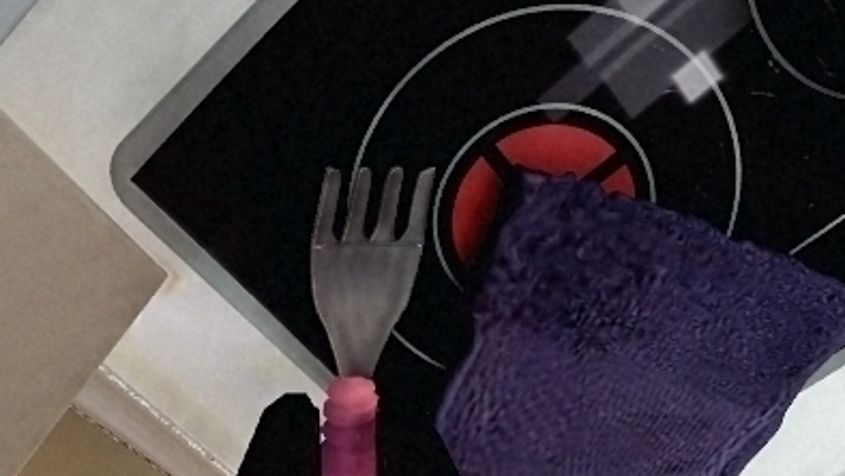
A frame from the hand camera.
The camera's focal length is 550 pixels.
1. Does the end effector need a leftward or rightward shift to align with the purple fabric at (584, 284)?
right
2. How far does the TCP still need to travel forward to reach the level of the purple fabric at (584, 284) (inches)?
0.8 in
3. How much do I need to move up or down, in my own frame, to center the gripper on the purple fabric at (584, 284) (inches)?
up: 1.1 in
